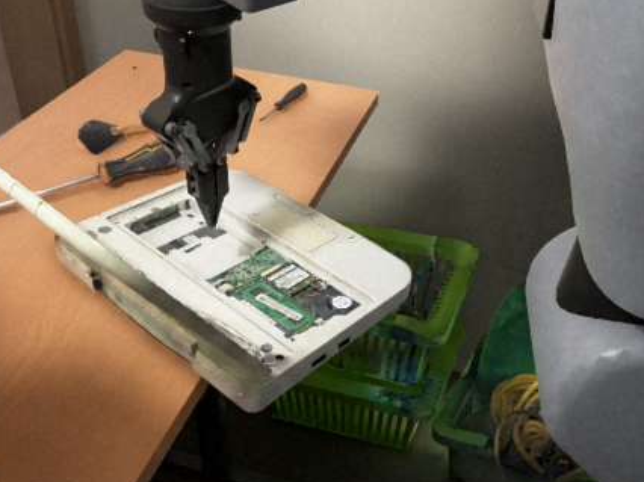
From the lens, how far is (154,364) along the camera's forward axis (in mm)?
579

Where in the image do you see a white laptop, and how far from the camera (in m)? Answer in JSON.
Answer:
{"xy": [242, 277], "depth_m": 0.641}

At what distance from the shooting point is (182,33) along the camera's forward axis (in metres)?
0.503

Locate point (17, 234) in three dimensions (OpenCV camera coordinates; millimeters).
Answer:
(-285, -6, 711)

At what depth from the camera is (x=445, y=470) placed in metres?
1.458

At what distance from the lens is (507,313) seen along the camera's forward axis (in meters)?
1.379

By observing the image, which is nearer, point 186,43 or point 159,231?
point 186,43

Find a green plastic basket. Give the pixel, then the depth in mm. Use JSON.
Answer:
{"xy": [366, 419], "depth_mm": 1546}

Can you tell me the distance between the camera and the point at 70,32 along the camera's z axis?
104.4 centimetres

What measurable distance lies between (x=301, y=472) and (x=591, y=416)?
3.242 feet

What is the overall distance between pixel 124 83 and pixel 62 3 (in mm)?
151

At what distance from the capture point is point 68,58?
1.055m

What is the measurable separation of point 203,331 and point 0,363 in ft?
0.722

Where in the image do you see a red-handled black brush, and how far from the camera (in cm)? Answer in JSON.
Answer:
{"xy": [88, 139], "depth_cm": 84.8}

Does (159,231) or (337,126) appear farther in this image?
(337,126)

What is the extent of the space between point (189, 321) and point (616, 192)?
257 millimetres

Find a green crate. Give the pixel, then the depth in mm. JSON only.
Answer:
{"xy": [458, 411], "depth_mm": 1360}

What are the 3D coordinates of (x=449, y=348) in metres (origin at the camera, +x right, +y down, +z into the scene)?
(0.252, 0.211, 1.472)

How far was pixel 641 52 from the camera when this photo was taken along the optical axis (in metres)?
0.351

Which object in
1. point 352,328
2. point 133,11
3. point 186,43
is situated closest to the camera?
point 186,43

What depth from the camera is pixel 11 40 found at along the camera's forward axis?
3.448 ft

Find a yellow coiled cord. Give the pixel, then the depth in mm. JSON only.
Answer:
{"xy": [502, 402], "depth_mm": 1332}
